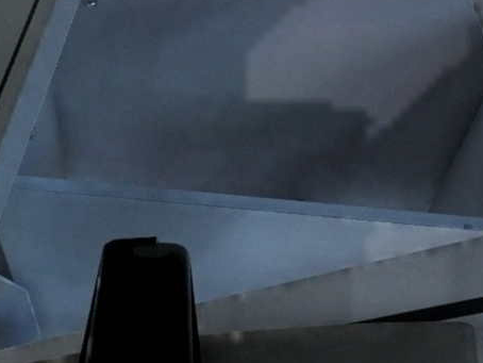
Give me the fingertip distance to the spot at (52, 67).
16.5 cm.
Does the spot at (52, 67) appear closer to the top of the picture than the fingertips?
Yes.
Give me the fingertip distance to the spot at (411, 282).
4.7 cm.
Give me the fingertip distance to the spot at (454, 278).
5.0 cm.
